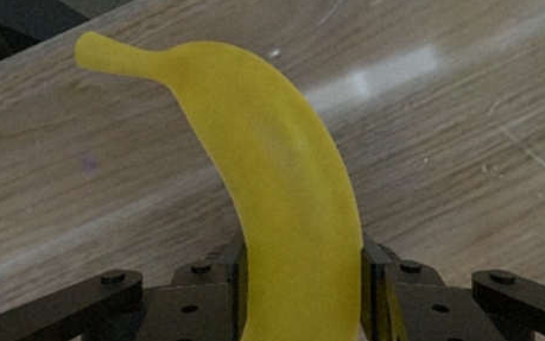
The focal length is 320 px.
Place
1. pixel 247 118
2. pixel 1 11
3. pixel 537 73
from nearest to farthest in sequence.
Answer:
pixel 247 118, pixel 537 73, pixel 1 11

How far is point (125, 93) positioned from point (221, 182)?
77 mm

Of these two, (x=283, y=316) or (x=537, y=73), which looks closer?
(x=283, y=316)

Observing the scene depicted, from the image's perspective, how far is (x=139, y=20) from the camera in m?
0.18

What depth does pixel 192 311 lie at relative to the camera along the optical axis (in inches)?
2.11

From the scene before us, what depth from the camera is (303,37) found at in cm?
17.9

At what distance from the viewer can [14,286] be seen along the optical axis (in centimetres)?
20.3

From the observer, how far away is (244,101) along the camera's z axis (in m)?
0.09

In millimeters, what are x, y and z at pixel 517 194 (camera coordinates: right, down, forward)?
(141, 12, 178)

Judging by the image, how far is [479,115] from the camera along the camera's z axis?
0.576 ft

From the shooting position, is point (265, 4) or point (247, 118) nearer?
point (247, 118)

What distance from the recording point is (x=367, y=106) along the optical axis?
0.590 feet

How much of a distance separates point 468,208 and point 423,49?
3.76 inches

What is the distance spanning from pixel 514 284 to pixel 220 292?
6.2 centimetres

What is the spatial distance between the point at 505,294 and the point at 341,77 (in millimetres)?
139

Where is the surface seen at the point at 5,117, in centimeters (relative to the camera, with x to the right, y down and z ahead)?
(-15.5, -3.4, 19.5)

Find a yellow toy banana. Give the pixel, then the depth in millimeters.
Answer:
(255, 107), 89 millimeters

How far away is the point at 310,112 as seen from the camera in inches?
3.77
